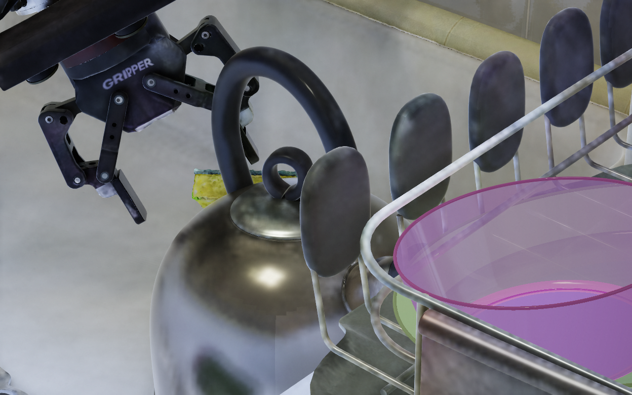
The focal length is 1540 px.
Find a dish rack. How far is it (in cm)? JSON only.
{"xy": [371, 348], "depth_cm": 72.3}
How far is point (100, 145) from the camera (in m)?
1.299
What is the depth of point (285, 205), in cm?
93.1
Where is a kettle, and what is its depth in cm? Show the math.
Position in the image: (265, 218)
Endpoints: (263, 237), (277, 148)
Size in pixels = √((277 − 263)² + (237 − 148)²) = 90 px
Real size ≈ 5.5 cm
Depth = focal length × real size / size in pixels = 1540 × 5.5 / 90 = 94.1 cm
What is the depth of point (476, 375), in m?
0.572
